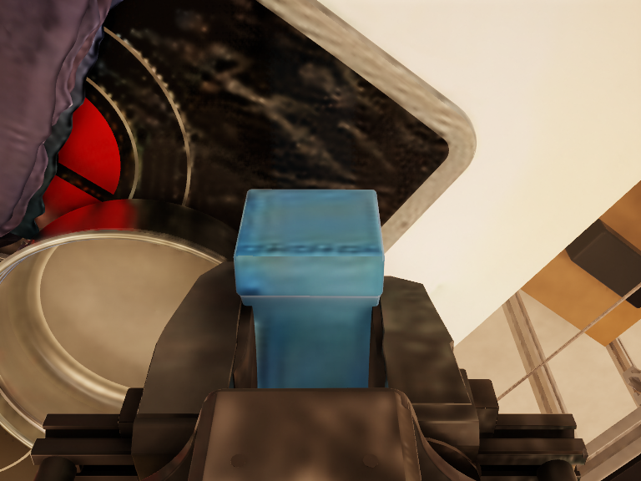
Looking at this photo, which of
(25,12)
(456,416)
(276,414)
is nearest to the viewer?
(276,414)

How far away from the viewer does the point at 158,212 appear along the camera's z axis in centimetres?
19.6

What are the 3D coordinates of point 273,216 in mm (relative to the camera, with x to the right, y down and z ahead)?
(-10, -5, 145)

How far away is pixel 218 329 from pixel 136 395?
20 mm

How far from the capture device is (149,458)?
0.389 feet

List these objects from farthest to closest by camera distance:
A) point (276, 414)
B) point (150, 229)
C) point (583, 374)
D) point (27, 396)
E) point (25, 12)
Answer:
1. point (583, 374)
2. point (27, 396)
3. point (150, 229)
4. point (25, 12)
5. point (276, 414)

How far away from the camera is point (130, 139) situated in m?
0.198

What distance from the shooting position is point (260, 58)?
18.6 centimetres

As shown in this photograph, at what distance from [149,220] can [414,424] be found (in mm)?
118

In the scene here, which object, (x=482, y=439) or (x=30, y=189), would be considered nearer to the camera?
(x=482, y=439)

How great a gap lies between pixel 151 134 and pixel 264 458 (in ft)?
0.435

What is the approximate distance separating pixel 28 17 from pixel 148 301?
0.323 ft

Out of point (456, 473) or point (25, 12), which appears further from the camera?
point (25, 12)

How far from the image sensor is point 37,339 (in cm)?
23.4

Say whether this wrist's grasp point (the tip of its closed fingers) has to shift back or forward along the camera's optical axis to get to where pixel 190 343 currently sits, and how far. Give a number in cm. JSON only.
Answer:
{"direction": "back", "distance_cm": 3.4}

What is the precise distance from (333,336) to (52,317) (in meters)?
0.118

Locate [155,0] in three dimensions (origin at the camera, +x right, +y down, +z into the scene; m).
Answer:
(-0.042, -0.061, 0.177)

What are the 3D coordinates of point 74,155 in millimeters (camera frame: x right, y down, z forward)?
(-71, -24, 201)

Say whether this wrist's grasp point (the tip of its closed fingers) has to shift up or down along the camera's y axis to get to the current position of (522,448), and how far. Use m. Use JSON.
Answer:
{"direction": "down", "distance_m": 0.021}

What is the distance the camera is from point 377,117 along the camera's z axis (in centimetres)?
19.5

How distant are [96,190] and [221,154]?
0.131 feet

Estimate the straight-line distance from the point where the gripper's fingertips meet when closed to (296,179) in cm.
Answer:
5.2

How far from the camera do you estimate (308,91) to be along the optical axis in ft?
0.625

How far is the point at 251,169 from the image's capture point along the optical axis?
20.4 centimetres

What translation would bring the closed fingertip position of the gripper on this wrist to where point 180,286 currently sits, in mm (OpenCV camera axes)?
(-43, -2, 57)

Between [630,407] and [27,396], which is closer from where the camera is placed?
[27,396]

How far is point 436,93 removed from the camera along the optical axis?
0.634 ft
